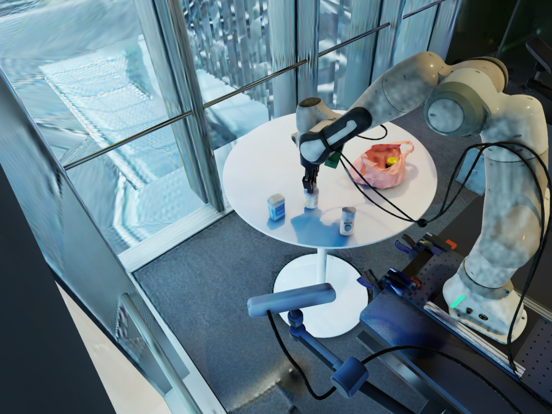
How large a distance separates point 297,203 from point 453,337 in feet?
2.248

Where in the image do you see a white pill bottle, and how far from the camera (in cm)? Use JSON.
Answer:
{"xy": [312, 202], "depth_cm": 130.9}

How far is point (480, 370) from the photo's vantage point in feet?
3.060

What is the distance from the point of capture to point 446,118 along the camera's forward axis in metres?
0.672

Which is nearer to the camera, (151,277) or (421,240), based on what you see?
(421,240)

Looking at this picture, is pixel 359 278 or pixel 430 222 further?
pixel 430 222

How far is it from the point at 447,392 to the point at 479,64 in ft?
2.577

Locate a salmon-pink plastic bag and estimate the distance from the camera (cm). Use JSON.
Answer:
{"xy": [392, 176], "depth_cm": 133.4}

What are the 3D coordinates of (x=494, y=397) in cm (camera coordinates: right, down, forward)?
(55.2, 48.0, 88.7)

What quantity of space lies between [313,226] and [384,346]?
1.140 m

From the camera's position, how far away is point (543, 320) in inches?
39.64

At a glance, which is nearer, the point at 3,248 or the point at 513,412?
the point at 3,248

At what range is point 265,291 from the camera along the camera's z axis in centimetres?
231.8

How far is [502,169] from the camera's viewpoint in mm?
711

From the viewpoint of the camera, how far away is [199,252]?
2573 mm

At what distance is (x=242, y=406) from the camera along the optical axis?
1.849 metres

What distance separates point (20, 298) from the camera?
0.894 ft

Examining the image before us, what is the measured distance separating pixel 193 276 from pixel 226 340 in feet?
1.746

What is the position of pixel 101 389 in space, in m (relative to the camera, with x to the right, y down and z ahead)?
(-0.167, 0.175, 0.338)
